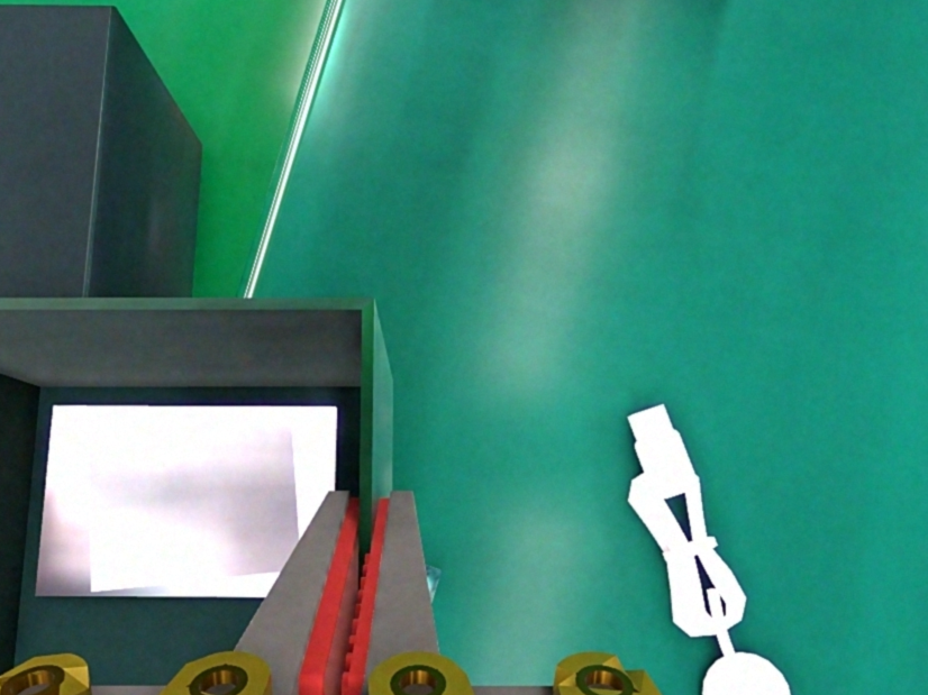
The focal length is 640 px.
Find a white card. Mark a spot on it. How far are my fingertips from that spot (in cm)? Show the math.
Where the fingertips would meet: pixel (370, 548), depth ≈ 13.2 cm
White card: pixel (194, 535), depth ≈ 17.8 cm
Ahead = object depth − fingertip depth = 17.8 − 13.2 = 4.6 cm
Right of the fingertips ≈ -5.3 cm
Down from the fingertips ≈ 0.6 cm
Total distance = √(ahead² + right² + down²) = √(4.6² + (-5.3)² + 0.6²) = 7.0 cm
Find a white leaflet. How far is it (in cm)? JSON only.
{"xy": [73, 441], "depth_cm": 18.4}
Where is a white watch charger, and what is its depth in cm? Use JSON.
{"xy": [739, 684], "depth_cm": 21.3}
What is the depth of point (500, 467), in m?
0.231
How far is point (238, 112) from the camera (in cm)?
26.6
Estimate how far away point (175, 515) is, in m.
0.179
